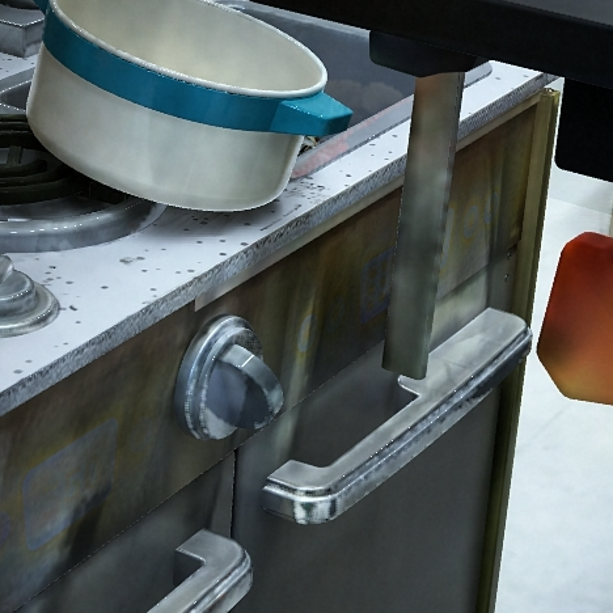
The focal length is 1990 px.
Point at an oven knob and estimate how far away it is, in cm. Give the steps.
Position in the image: (239, 372)
Opposite edges: (196, 392), (272, 371)
Span in pixels = √((272 - 196)² + (392 - 371)²) = 79 px
Physical span ≈ 3.3 cm
Distance = focal length · physical span / span in pixels = 1990 · 3.3 / 79 = 83.1 cm
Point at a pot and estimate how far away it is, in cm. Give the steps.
Position in the image: (147, 88)
Opposite edges: (36, 59), (306, 136)
Span in pixels = √((306 - 36)² + (136 - 59)²) = 281 px
Physical span ≈ 11.9 cm
Distance = focal length · physical span / span in pixels = 1990 · 11.9 / 281 = 84.3 cm
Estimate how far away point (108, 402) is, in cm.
77.9
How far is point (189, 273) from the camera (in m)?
0.81
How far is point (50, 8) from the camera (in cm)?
83.8
